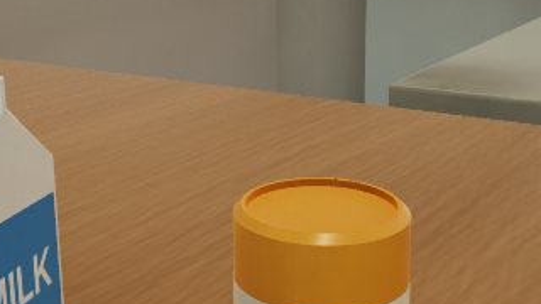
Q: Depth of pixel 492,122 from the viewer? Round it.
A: 54 cm
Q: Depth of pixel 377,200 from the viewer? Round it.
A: 21 cm
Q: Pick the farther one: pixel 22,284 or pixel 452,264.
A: pixel 452,264
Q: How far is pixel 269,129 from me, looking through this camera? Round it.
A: 53 cm
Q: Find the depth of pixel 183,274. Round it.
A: 32 cm
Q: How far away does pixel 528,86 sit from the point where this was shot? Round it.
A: 71 cm
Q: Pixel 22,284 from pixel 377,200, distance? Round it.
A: 9 cm
